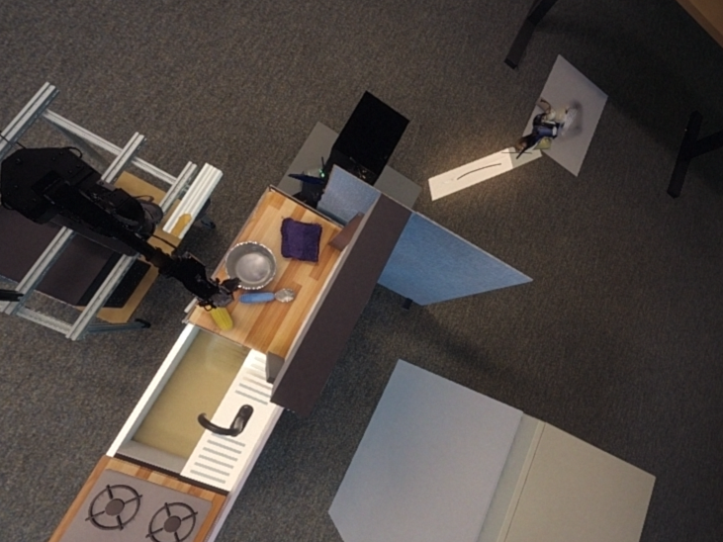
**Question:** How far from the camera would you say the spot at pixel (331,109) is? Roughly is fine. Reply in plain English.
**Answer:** The distance from the camera to the spot at pixel (331,109) is 1.6 metres.

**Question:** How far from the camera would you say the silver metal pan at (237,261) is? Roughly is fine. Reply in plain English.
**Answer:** The distance from the camera to the silver metal pan at (237,261) is 1.0 metres.

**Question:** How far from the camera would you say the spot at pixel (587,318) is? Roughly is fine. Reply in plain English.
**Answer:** The distance from the camera to the spot at pixel (587,318) is 1.8 metres.

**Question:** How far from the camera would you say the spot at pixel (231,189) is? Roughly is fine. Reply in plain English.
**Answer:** The distance from the camera to the spot at pixel (231,189) is 1.5 metres.

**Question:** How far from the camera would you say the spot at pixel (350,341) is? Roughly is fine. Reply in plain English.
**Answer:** The distance from the camera to the spot at pixel (350,341) is 1.5 metres.

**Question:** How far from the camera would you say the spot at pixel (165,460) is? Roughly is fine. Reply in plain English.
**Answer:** The distance from the camera to the spot at pixel (165,460) is 0.9 metres.

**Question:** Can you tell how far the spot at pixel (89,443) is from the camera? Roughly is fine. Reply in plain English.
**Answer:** From where the picture was taken, the spot at pixel (89,443) is about 1.3 metres away.

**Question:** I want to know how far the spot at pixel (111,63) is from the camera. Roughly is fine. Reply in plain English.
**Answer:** The depth of the spot at pixel (111,63) is 1.5 metres.

